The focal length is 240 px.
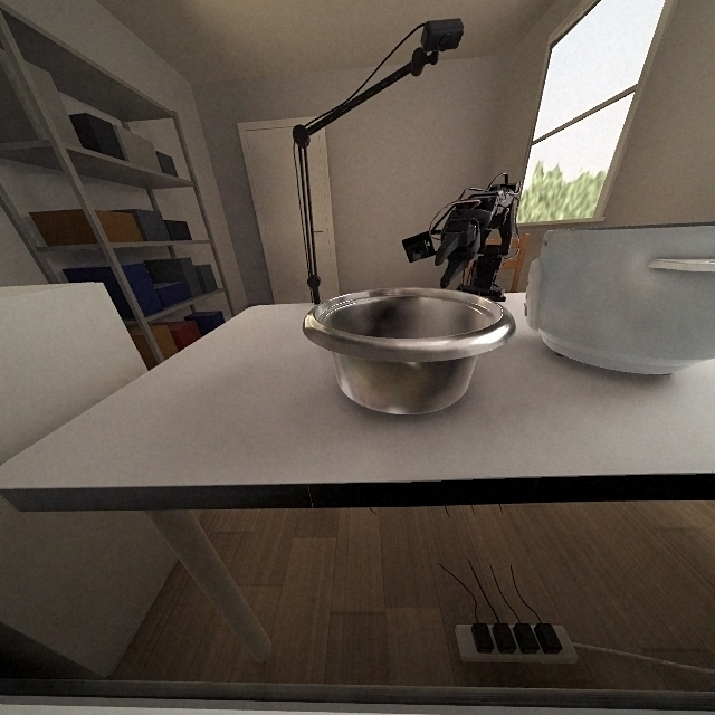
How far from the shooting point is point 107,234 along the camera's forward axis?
1.345 metres

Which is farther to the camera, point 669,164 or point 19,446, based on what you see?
point 669,164

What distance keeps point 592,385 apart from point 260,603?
3.113 ft

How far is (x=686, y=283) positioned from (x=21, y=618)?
105.7cm

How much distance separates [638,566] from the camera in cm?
70.7

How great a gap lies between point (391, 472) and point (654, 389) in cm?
33.0

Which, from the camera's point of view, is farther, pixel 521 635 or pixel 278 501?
pixel 521 635

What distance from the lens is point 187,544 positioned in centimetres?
34.8

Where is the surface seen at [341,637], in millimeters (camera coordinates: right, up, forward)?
(-41, -715, 614)

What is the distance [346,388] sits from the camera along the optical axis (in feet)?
0.881

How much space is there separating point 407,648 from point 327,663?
19.5cm

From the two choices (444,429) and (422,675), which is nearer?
(444,429)

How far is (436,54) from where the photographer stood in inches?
18.47

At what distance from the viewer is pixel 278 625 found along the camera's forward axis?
64.0cm

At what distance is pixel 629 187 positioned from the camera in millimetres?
1403

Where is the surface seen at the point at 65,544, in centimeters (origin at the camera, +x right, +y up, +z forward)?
(-59.1, -37.9, 48.7)

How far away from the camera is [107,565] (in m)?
0.562
